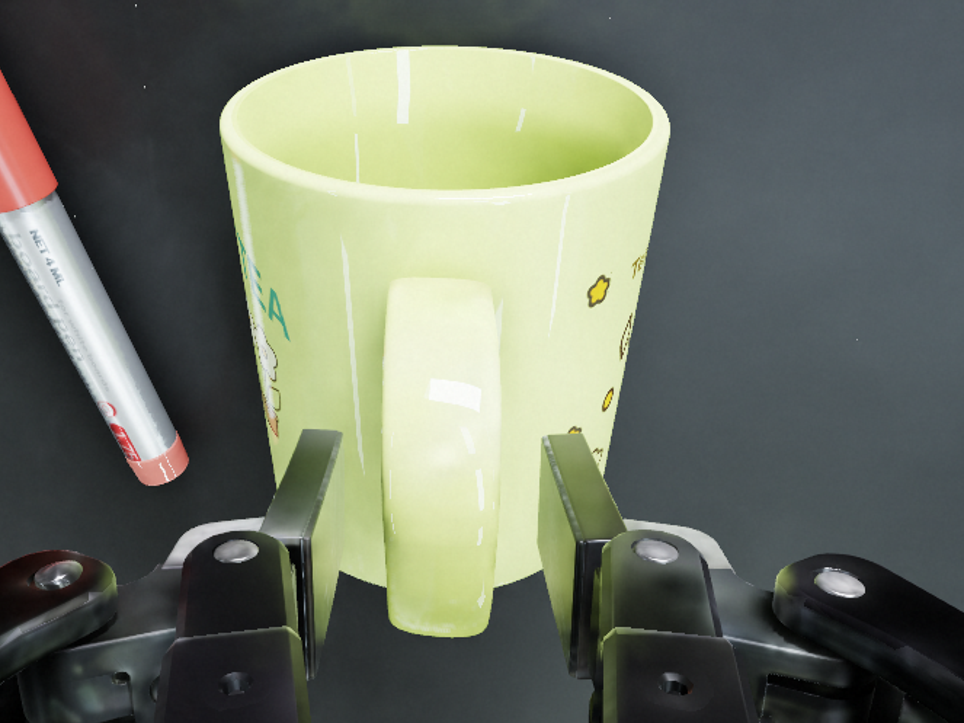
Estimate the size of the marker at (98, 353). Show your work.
True size ≈ 8.8 cm
Endpoints: (25, 206), (163, 482)
Size in the image = √((163 − 25)² + (482 − 206)²) = 309 px
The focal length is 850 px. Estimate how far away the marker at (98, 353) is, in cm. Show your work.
Distance = focal length × true size ÷ size in the image = 850 × 8.8 ÷ 309 = 24.2 cm
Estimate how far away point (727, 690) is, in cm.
6.8
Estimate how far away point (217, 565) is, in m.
0.09
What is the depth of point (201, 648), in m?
0.07
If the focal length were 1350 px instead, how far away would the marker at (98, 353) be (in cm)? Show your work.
Distance = focal length × true size ÷ size in the image = 1350 × 8.8 ÷ 309 = 38.4 cm
